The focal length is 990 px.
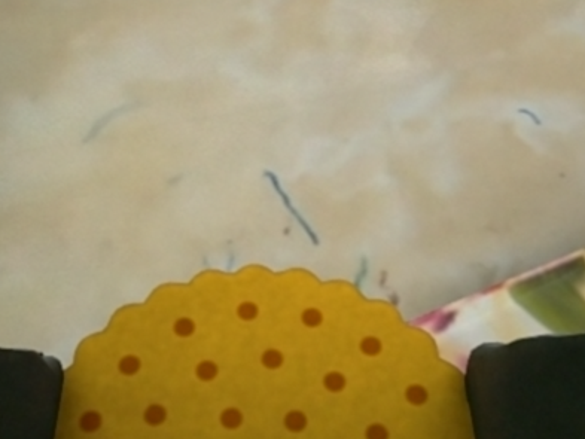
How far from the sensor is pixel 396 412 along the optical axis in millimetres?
99

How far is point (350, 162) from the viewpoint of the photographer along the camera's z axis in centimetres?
24.6

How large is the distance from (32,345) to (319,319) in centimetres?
13.3

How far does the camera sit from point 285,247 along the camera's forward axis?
233mm

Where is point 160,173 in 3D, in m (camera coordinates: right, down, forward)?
(-0.033, -0.012, 0.247)

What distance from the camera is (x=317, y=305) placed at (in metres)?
0.105

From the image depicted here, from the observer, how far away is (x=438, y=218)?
23.6 centimetres

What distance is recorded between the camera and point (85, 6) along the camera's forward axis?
0.282 m

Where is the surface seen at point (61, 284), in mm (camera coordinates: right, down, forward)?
(-53, 15, 230)

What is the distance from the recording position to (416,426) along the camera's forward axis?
3.87 inches

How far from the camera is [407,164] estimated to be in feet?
0.803

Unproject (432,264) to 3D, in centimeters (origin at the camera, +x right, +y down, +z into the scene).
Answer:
(3.2, 1.0, 22.9)

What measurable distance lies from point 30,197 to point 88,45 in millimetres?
52

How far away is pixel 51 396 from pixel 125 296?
5.22 inches

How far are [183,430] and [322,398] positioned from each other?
1.4cm

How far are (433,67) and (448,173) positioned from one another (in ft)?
0.115

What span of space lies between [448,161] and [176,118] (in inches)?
2.79

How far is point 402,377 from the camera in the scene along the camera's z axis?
0.101 meters
